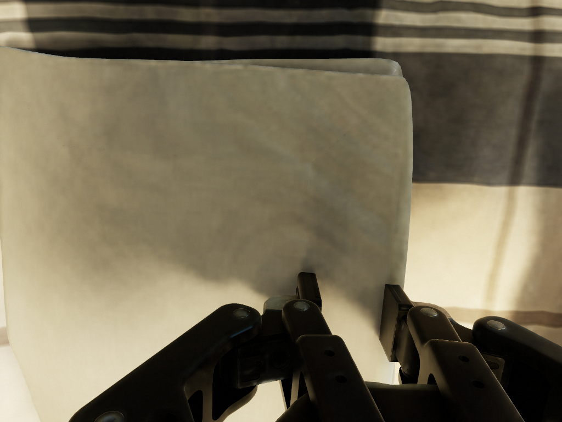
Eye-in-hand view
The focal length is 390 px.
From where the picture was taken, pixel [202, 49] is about 180 mm away.
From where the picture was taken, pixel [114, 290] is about 163 mm away.
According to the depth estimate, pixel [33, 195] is 156 mm from the camera.
